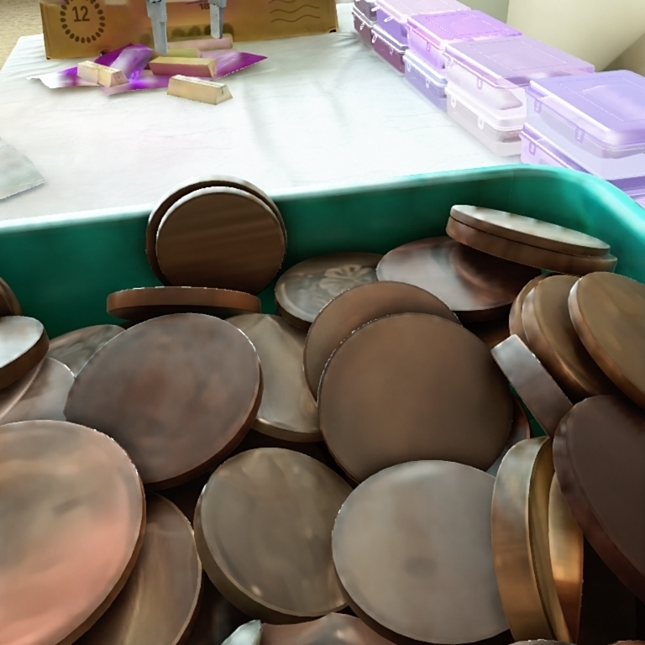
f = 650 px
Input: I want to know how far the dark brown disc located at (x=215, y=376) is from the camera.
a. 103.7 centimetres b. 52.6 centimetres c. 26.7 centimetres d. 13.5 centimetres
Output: c. 26.7 centimetres
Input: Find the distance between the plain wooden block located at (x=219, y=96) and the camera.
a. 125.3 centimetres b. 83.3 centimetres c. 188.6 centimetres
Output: b. 83.3 centimetres
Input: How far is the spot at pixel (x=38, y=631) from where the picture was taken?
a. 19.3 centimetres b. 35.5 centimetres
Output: a. 19.3 centimetres
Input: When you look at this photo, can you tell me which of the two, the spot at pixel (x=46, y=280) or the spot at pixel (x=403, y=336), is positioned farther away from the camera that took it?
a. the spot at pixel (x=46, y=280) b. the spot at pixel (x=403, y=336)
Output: a. the spot at pixel (x=46, y=280)
